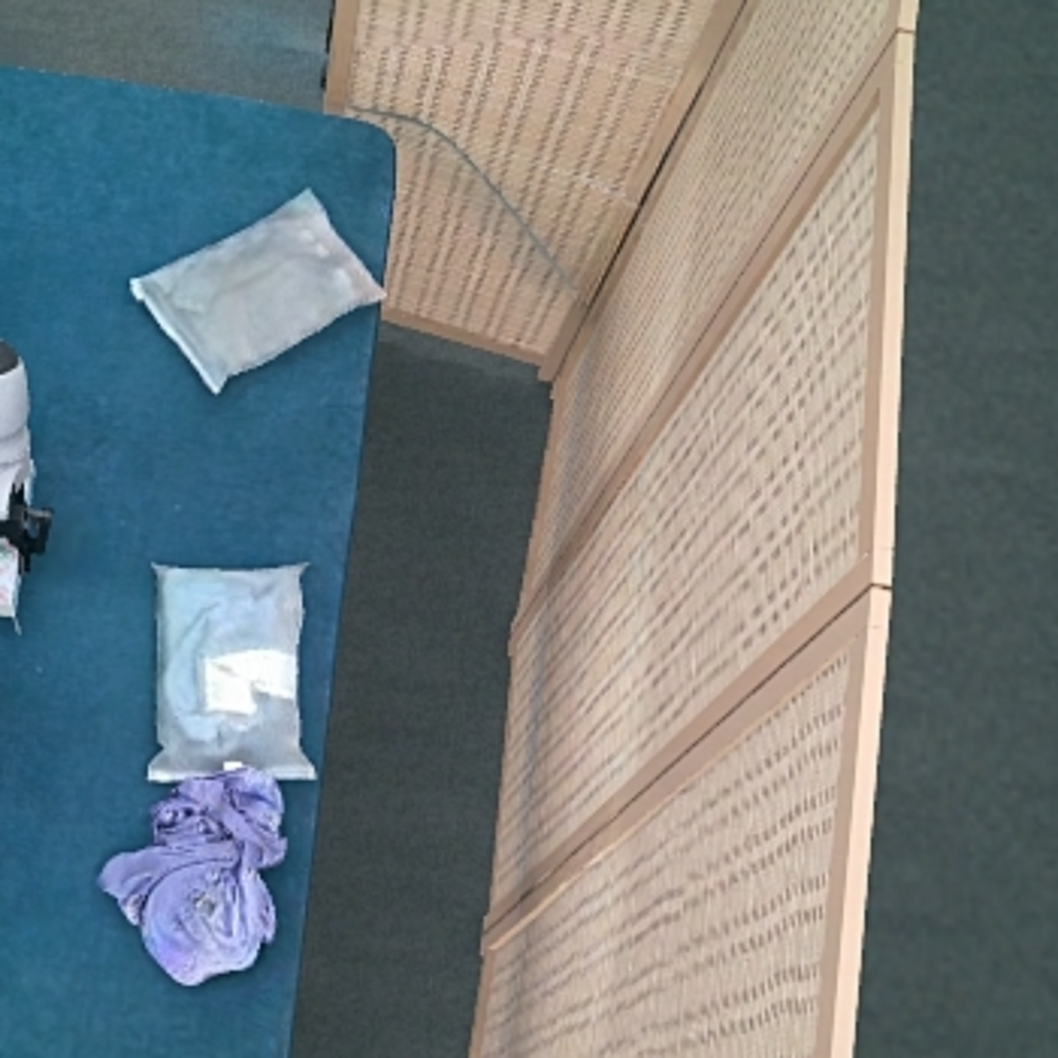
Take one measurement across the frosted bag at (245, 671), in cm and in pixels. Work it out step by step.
Real span ≈ 16.7 cm
Edges: (157, 671), (296, 671)
Apparent span = 296 - 157 = 139 px
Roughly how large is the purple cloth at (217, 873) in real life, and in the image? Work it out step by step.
Real span ≈ 21.3 cm
Edges: (163, 801), (271, 946)
Apparent span = √((271 - 163)² + (946 - 801)²) = 181 px
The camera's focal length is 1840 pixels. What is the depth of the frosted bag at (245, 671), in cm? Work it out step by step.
Depth = focal length · real span / apparent span = 1840 · 16.7 / 139 = 221.1 cm
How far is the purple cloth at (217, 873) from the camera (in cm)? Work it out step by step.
Depth = focal length · real span / apparent span = 1840 · 21.3 / 181 = 216.5 cm
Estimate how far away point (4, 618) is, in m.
2.247
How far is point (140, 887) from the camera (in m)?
2.116
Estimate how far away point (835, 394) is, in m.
1.531
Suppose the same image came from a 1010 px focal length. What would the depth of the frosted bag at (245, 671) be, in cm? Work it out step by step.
Depth = focal length · real span / apparent span = 1010 · 16.7 / 139 = 121.3 cm
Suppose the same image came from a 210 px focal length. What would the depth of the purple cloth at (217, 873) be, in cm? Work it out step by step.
Depth = focal length · real span / apparent span = 210 · 21.3 / 181 = 24.7 cm
